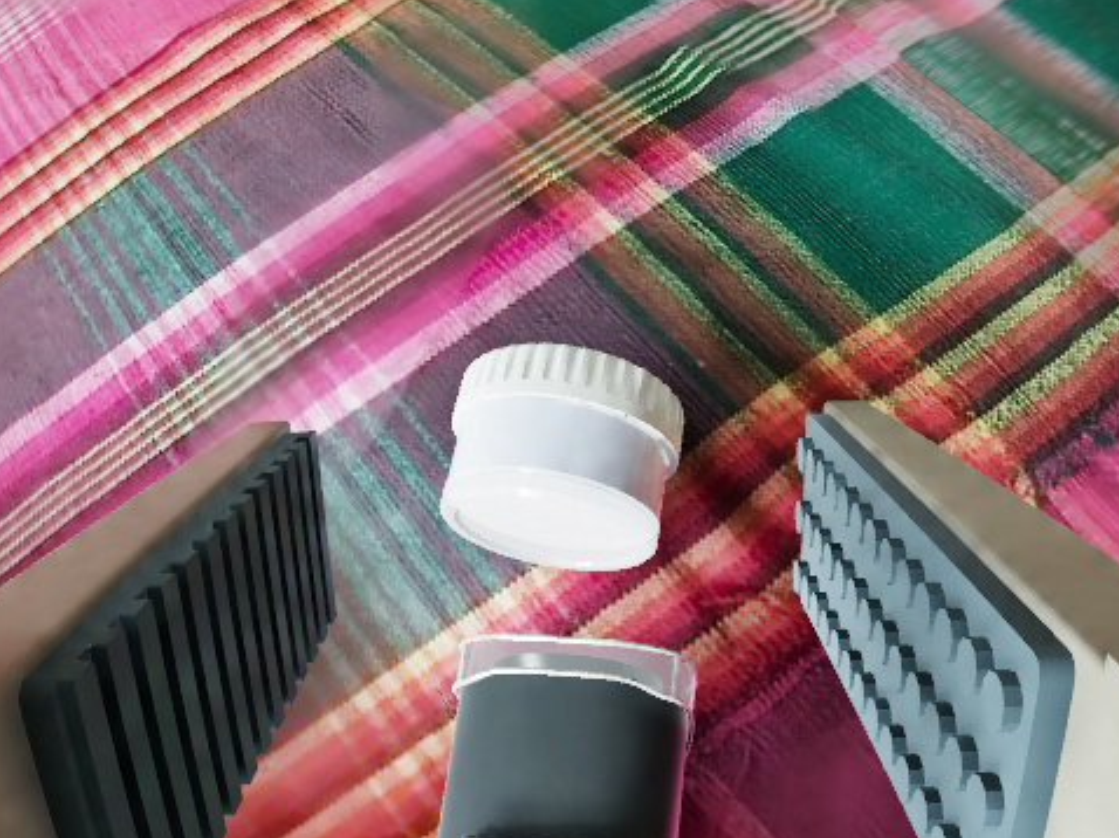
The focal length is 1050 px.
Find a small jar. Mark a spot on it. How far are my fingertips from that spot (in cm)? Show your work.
Where the fingertips would meet: at (559, 510), depth ≈ 10.1 cm
Small jar: at (537, 504), depth ≈ 11.9 cm
Ahead = object depth − fingertip depth = 11.9 − 10.1 = 1.8 cm
Right of the fingertips ≈ -0.2 cm
Down from the fingertips ≈ -0.1 cm
Distance = √(ahead² + right² + down²) = √(1.8² + (-0.2)² + (-0.1)²) = 1.8 cm
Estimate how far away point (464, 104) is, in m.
0.177
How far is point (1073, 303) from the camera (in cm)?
14.3
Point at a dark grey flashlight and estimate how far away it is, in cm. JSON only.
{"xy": [563, 712], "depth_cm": 11.0}
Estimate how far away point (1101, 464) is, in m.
0.133
